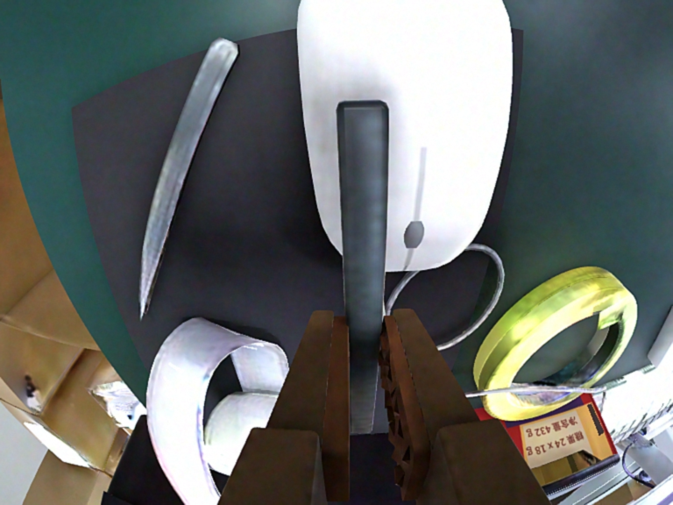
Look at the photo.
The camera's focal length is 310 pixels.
How far is the light grey cord at [494, 258] from me, looking through this camera in centimetres? Answer: about 11.3 centimetres
From this vantage point, how far off is the yellow tape roll at [529, 331] in centimetres? Answer: about 11.4 centimetres
So how far away from us is the surface at [389, 465] in this picture in centimetres? Answer: about 16.3 centimetres
distance camera the surface at [75, 276]
Answer in centimetres. Answer: about 13.1 centimetres
Say whether the surface at [295, 46] sits closer to the lens than the surface at [158, 267] does. Answer: yes
